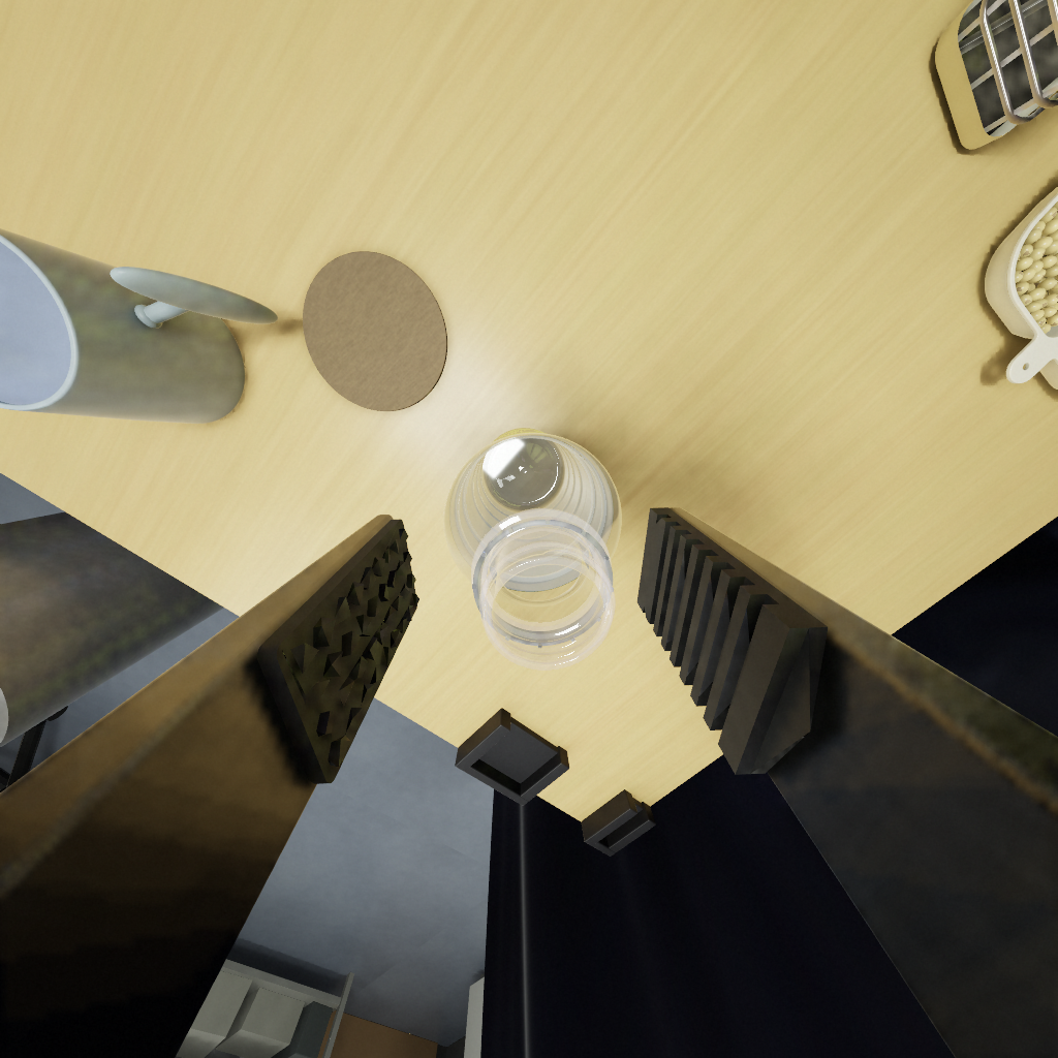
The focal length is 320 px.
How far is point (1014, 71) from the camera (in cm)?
20.0
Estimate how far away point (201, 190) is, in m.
0.206
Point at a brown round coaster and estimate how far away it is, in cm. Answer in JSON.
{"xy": [365, 358], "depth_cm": 23.5}
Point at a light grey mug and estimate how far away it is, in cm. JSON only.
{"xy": [62, 328], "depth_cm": 20.1}
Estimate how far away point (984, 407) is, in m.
0.266
